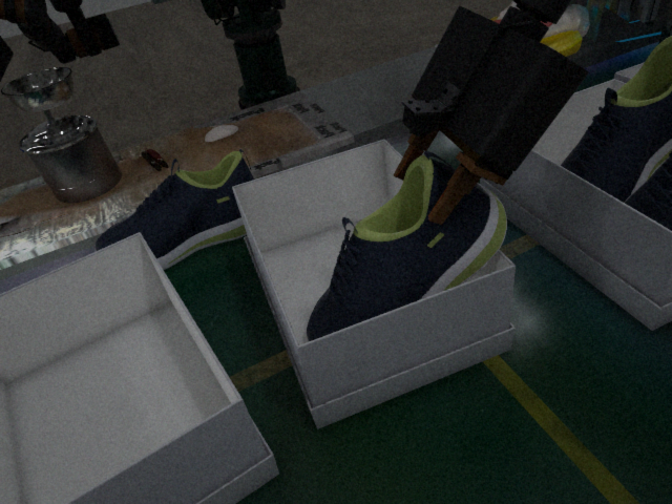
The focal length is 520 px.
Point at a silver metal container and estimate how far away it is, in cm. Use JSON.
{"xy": [60, 159], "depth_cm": 84.6}
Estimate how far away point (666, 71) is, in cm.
64.0
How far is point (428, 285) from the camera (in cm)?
51.3
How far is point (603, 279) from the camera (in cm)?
60.2
